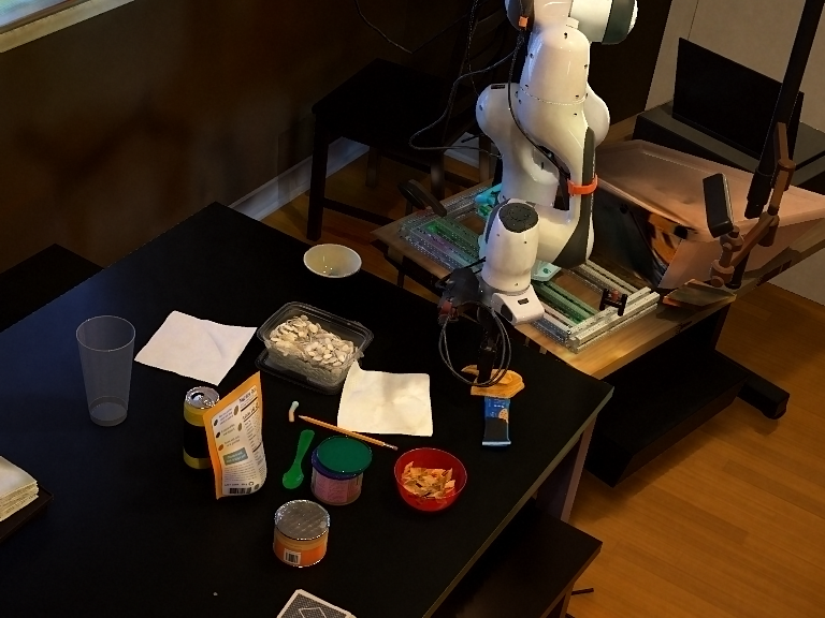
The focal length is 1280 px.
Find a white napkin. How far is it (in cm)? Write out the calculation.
Location: (379, 413)
Opposite edges: (341, 393), (430, 408)
Apparent size = sqrt((430 - 341)^2 + (408 - 393)^2) = 90 px
Real size ≈ 16.1 cm
Distance from the camera = focal length * real size / apparent size = 1280 * 16.1 / 90 = 229.0 cm
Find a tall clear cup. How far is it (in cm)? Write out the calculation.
Location: (113, 376)
Opposite edges: (105, 315), (105, 425)
Apparent size = 425 - 315 = 110 px
Real size ≈ 18.9 cm
Distance from the camera = focal length * real size / apparent size = 1280 * 18.9 / 110 = 219.9 cm
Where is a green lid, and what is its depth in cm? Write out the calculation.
Location: (348, 455)
Opposite edges: (317, 455), (371, 455)
Apparent size = 371 - 317 = 54 px
Real size ≈ 8.8 cm
Distance from the camera = focal length * real size / apparent size = 1280 * 8.8 / 54 = 208.6 cm
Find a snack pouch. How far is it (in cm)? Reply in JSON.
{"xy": [241, 420], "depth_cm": 200.2}
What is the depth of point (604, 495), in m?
3.24
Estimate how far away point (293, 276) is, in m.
2.57
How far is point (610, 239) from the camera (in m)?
2.74
